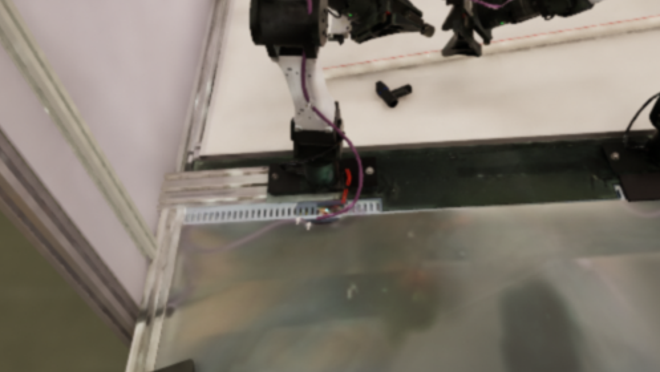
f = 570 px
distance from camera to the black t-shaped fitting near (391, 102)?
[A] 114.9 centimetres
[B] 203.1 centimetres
A
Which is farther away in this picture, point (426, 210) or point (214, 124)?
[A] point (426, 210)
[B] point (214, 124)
B
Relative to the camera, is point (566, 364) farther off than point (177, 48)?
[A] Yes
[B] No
B
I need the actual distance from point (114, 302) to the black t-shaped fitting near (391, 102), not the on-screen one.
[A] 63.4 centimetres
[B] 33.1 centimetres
A
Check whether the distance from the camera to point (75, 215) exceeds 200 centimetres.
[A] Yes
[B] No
B
